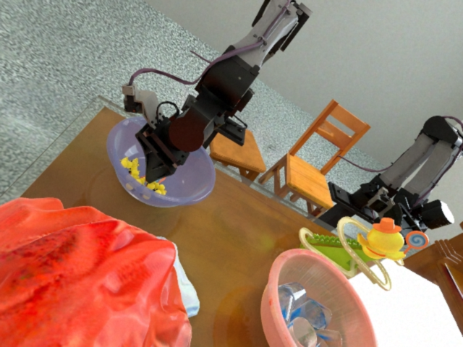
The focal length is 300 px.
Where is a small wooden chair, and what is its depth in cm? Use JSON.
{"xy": [296, 170], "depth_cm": 156.1}
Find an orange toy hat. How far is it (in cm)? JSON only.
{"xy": [385, 223], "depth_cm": 63.9}
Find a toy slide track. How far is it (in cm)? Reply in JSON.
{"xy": [338, 249], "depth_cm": 73.5}
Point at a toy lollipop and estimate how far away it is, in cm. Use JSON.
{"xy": [419, 238], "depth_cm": 64.2}
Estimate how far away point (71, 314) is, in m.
0.24
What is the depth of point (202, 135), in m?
0.45
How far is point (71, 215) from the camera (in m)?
0.31
